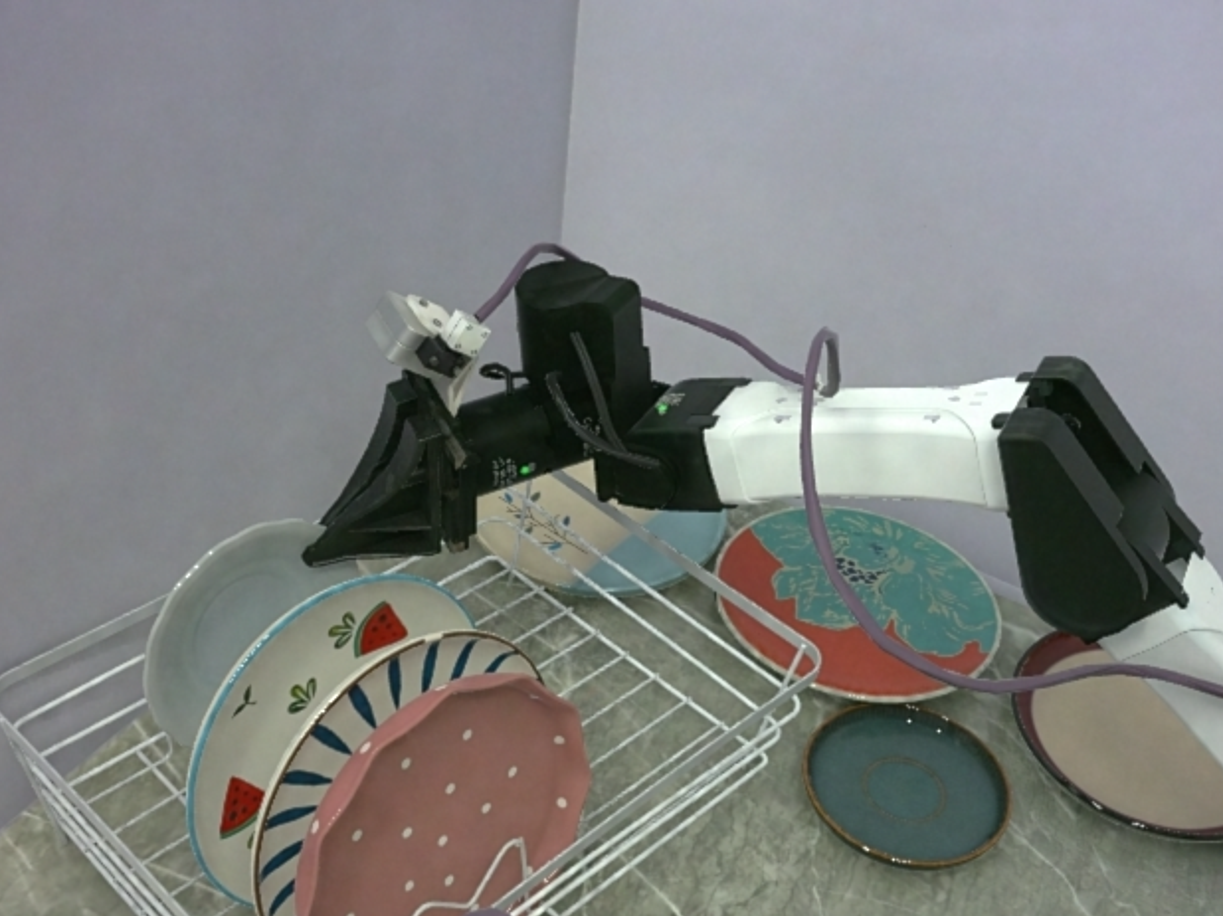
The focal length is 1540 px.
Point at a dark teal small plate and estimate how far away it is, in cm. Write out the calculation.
Pixel: (873, 772)
Opposite edges: (809, 738), (1002, 834)
Apparent span = √((1002 − 809)² + (834 − 738)²) = 216 px
Real span ≈ 14.1 cm
Distance from the camera = focal length × real span ÷ apparent span = 1540 × 14.1 ÷ 216 = 100.5 cm
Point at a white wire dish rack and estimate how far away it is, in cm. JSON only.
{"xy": [671, 778], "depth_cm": 88.0}
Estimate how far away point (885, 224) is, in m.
1.157
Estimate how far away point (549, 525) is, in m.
1.205
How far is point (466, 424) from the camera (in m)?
0.903
